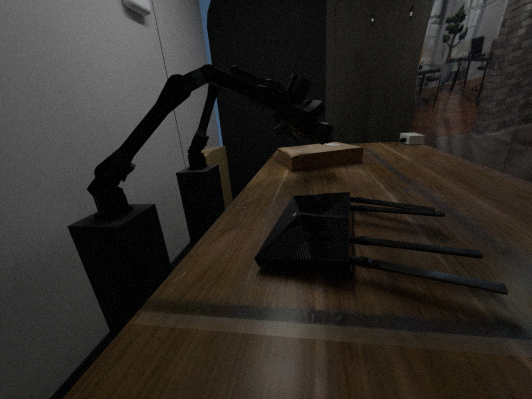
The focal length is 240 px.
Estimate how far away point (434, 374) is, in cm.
20.2
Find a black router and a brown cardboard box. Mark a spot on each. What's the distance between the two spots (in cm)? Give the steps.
Black router: pixel (312, 237), depth ≈ 36.4 cm
Brown cardboard box: pixel (338, 156), depth ≈ 89.3 cm
Offset in the image plane ≈ 29.4 cm
Depth offset = 89.3 − 36.4 = 52.9 cm
Distance = √(offset in the image plane² + depth offset²) = √(29.4² + 52.9²) = 60.5 cm
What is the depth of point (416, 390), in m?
0.193
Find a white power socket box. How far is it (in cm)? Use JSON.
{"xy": [416, 137], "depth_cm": 116.4}
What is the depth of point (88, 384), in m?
0.218
